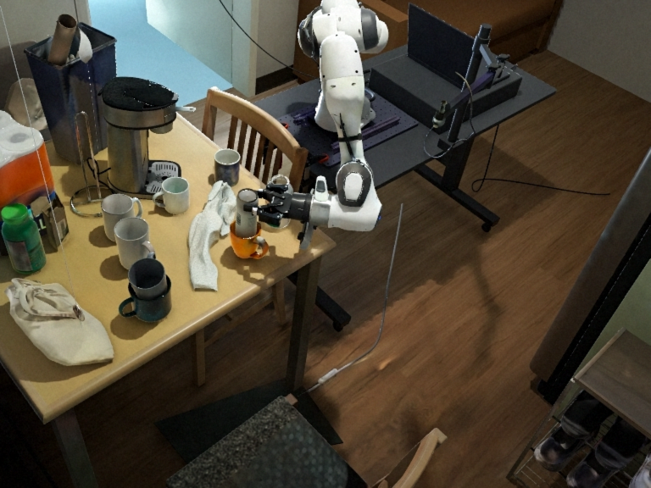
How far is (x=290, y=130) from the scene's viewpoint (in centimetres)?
227.9

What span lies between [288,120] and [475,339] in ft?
3.93

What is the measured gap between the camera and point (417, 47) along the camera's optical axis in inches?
98.26

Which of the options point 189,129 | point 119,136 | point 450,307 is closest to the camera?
point 119,136

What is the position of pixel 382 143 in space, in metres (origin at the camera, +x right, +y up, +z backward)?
(0.201, 0.353, -2.305)

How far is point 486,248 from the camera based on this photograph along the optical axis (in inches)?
123.11

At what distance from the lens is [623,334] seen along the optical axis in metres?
2.01

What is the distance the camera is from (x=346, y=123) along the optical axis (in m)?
1.74

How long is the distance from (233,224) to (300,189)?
632 mm

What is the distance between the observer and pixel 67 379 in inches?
59.97

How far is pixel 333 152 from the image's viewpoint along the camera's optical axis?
2211mm

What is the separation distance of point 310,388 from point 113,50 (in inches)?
53.78

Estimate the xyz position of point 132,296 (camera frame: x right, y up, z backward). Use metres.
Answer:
(-0.471, -0.129, -1.603)

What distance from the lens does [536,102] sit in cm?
262.5

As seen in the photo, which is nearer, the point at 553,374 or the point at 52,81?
the point at 52,81

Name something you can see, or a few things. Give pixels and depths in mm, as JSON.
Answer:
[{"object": "small cardboard box", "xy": [52, 233], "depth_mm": 1749}, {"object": "coffee maker", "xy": [119, 97], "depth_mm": 1780}, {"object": "orange mug", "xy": [237, 245], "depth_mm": 1798}, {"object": "chair", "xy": [294, 150], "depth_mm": 2077}]

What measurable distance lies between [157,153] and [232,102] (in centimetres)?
31.2

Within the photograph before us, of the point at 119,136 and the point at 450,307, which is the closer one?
the point at 119,136
